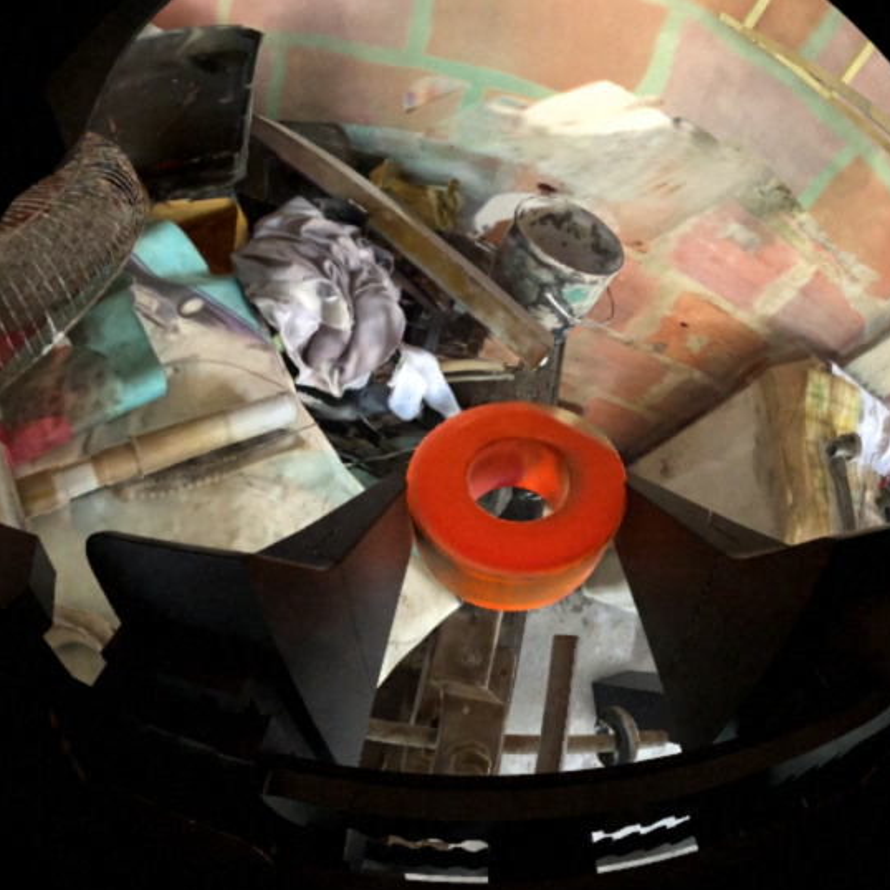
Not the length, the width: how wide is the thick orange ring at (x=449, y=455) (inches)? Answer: about 1.9in
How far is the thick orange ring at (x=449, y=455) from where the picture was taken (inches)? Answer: about 4.1in
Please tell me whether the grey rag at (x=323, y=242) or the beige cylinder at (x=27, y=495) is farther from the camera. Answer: the grey rag
